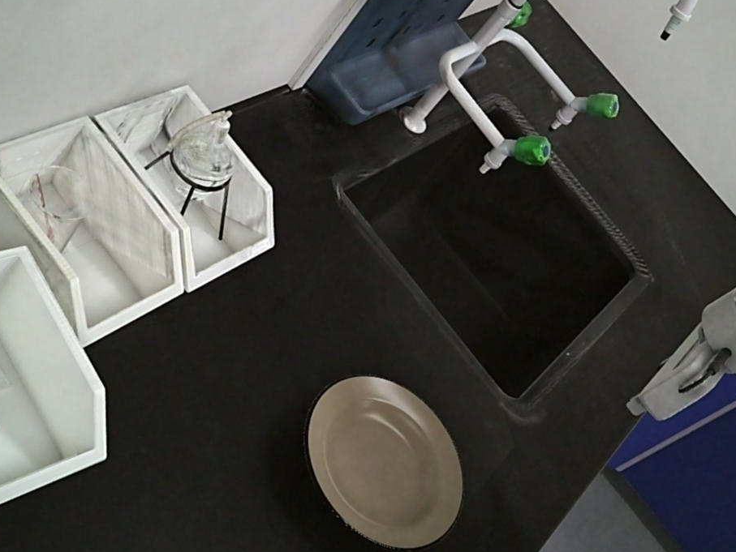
Distance of the beige circular plate at pixel [387, 439] from the lens?
Options: 0.78 m | 1.29 m | 2.12 m
1.29 m
Which is at less depth: the black tripod stand at pixel [165, 154] or point [43, 495]?
Options: point [43, 495] | the black tripod stand at pixel [165, 154]
point [43, 495]
Am I right that point [273, 132] is closer to the camera than point [301, 393], or not?
Options: No | Yes
No
what is distance of the clear glass vessel at pixel [192, 156] to the camera
Options: 2.86 m | 4.44 m | 1.84 m | 1.18 m
1.18 m
In this picture, how far from the camera is point [182, 379]?
Options: 1.20 m | 2.21 m
1.20 m
Can you estimate how far the black tripod stand at pixel [165, 154] is from the beige circular plate at pixel [387, 439]?
Options: 0.45 m | 0.26 m
0.45 m
What distance separates point [217, 395] from the camera?
Options: 1.22 m | 2.03 m
1.22 m
